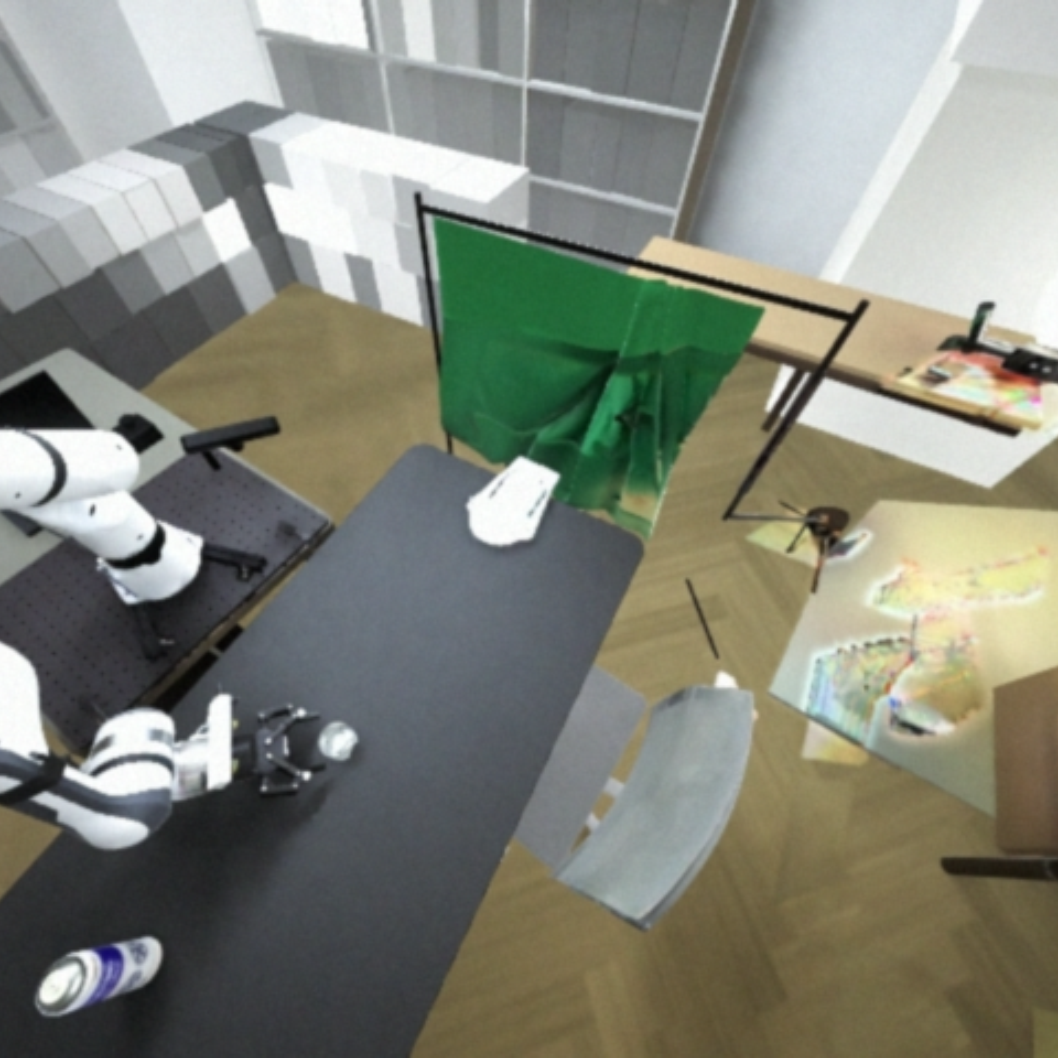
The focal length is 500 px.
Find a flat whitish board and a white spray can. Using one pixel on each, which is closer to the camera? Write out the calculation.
Flat whitish board: pixel (492, 508), depth ≈ 122.5 cm
White spray can: pixel (56, 986), depth ≈ 61.2 cm
Compare the depths: 61.2 < 122.5
Closer to the camera: white spray can
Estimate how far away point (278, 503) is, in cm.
123.4
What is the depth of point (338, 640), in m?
1.055
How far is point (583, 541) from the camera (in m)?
1.200
